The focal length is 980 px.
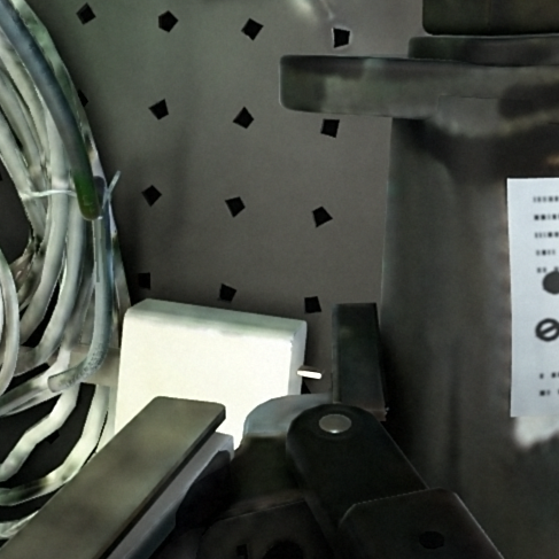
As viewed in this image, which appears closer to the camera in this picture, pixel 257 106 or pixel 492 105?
pixel 492 105

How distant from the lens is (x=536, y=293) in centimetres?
13.2

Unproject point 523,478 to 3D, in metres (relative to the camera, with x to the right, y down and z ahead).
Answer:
(0.034, 0.027, 0.138)

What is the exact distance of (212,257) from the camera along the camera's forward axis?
28.4cm

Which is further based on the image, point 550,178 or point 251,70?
point 251,70

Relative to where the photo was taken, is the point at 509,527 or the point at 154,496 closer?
the point at 154,496

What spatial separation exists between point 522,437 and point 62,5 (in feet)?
0.662

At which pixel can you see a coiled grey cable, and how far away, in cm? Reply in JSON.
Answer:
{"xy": [92, 261], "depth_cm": 28.1}

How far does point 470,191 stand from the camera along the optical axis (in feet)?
0.428

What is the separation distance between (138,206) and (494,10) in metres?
0.176

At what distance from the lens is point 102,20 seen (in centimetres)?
27.9

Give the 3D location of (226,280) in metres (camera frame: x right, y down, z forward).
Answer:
(-0.015, 0.000, 0.284)

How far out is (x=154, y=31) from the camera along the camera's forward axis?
0.906 ft

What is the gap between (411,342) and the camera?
14.1cm

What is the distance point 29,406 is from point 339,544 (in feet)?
0.692

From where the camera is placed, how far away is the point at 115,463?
0.355ft

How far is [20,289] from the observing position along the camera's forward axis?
289 mm

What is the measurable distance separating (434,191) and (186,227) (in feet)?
0.521
